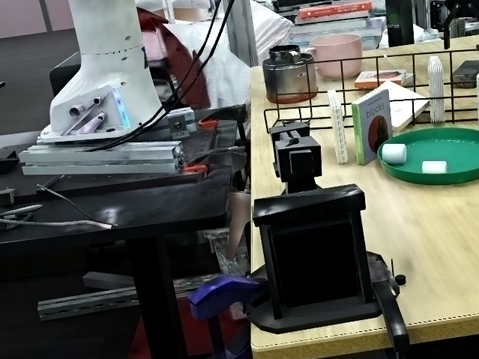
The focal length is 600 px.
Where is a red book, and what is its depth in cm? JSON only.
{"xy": [348, 7], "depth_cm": 187.1}
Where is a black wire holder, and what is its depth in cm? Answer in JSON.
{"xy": [462, 120], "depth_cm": 105.6}
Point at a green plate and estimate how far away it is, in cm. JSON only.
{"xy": [477, 161], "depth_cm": 87.9}
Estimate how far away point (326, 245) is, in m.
0.578
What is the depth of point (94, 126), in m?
1.045
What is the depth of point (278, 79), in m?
1.286
